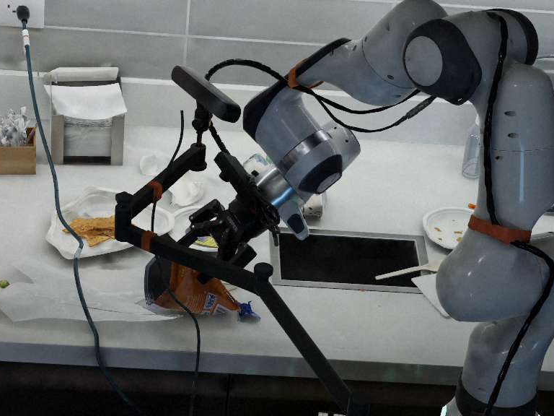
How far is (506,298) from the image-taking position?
218.1 cm

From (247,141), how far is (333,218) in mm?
311

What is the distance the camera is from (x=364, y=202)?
9.940ft

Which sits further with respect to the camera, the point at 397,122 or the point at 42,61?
the point at 42,61

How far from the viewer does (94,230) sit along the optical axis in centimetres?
285.6

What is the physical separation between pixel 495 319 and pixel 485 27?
15.94 inches

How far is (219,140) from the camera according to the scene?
103.60 inches

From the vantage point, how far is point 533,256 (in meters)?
2.204

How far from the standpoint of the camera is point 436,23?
2158 millimetres

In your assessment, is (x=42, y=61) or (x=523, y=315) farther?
(x=42, y=61)

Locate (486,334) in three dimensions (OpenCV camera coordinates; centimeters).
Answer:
(30.3, 18.3, 229.1)

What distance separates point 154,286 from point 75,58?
66.8 centimetres

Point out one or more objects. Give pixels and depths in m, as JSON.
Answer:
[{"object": "clear plastic packaging", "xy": [25, 301], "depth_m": 2.625}, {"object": "napkin holder", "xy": [71, 98], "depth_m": 3.053}, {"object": "packets", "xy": [9, 133], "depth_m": 2.969}]

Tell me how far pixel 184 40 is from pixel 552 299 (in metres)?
1.163

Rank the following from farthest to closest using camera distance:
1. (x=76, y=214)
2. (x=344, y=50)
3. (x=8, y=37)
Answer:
(x=8, y=37) → (x=76, y=214) → (x=344, y=50)

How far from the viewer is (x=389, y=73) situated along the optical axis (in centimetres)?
229.0

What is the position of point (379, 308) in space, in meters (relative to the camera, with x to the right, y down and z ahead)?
(0.178, 0.174, 2.738)

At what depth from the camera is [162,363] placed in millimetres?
2596
